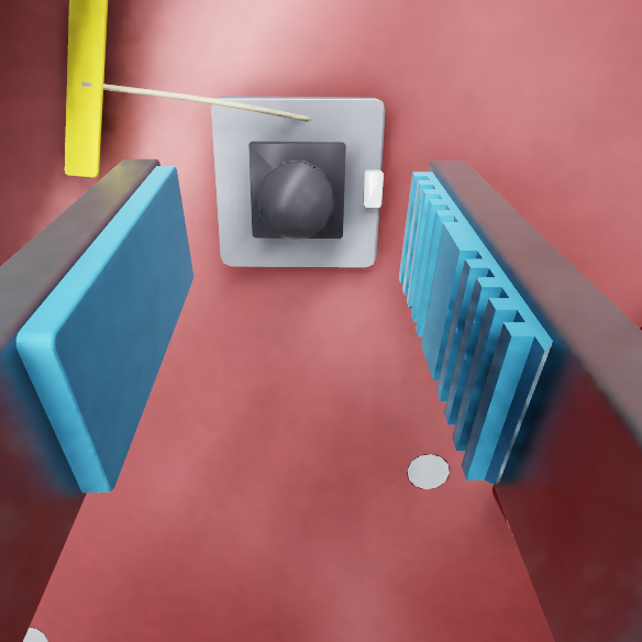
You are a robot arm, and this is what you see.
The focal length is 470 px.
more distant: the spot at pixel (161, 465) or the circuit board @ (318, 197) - The spot at pixel (161, 465).
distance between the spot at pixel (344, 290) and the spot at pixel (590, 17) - 8.1 cm.
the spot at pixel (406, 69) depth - 10.5 cm.
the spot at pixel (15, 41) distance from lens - 10.4 cm.
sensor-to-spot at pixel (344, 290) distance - 12.2 cm.
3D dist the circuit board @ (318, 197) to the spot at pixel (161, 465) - 10.0 cm.
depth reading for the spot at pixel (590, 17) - 10.1 cm.
